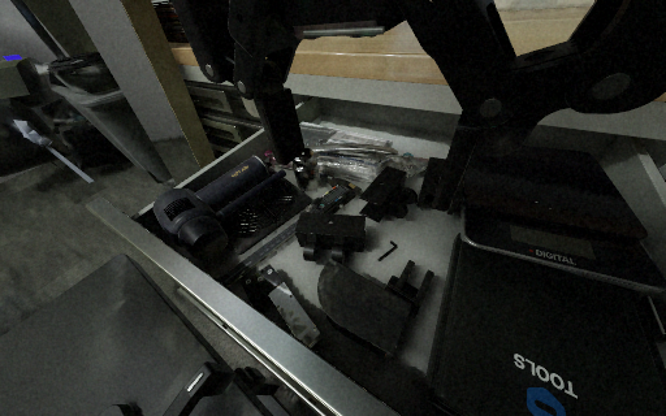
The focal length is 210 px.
Let me know the depth of the black bracket @ [338, 239]. Answer in a sentence.
Answer:
I'd estimate 23.3 centimeters.
does the hot air gun @ [202, 233] sit further than 33 centimeters away from the lens
Yes or no?
Answer:
No
Tell me the distance between the camera and pixel [273, 181]. Answer in a sentence.
Answer:
That's 30.6 centimeters.
Could you estimate how far the kitchen scale @ [523, 208] is from the camera? Tell me briefly.
Answer:
Roughly 22.6 centimeters from the viewpoint.
